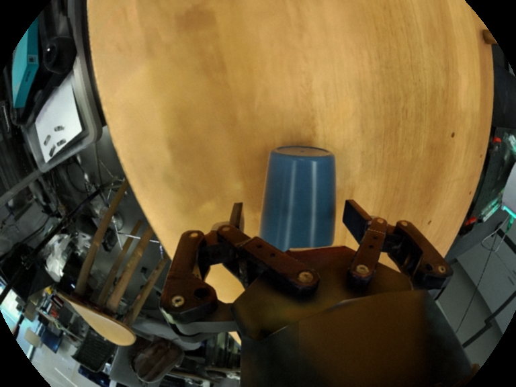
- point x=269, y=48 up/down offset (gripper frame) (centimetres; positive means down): -14.1
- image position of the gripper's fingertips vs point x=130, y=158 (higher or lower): lower
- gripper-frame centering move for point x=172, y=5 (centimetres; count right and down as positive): [-11.2, -19.6]
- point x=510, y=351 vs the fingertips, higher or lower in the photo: lower
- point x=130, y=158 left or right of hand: left
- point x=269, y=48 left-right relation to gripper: left
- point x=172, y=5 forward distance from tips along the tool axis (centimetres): 1.3
